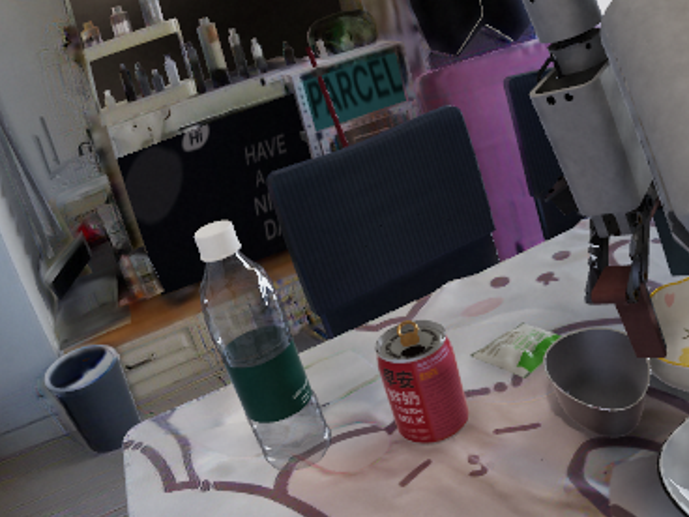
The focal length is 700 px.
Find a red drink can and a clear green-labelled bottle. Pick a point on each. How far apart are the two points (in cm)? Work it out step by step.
Red drink can: pixel (427, 398), depth ≈ 54.9 cm
Clear green-labelled bottle: pixel (238, 300), depth ≈ 50.5 cm
Difference in the image plane ≈ 16.3 cm
Depth difference = 54.9 − 50.5 = 4.4 cm
Total distance = √(difference in the image plane² + depth difference²) = √(16.3² + 4.4²) = 16.9 cm
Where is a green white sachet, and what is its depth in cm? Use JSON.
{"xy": [515, 349], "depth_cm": 66.1}
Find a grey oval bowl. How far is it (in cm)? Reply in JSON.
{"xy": [594, 398], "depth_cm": 57.6}
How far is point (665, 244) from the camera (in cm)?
48.9
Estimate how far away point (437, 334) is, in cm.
57.1
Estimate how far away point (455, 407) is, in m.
0.57
